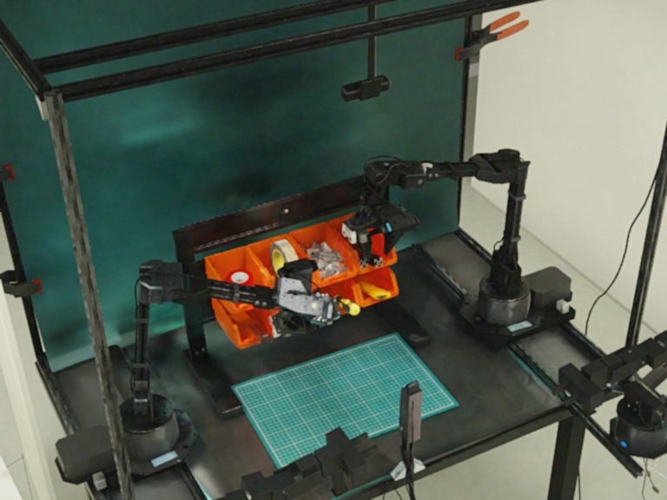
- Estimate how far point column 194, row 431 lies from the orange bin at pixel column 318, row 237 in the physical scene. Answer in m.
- About 0.5 m, straight-line.
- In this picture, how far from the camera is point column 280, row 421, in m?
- The depth is 2.3 m.
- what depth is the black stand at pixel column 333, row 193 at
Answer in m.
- Close to 2.4 m.
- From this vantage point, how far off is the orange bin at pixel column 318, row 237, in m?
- Maybe 2.4 m.
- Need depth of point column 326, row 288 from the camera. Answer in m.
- 2.5 m or so.
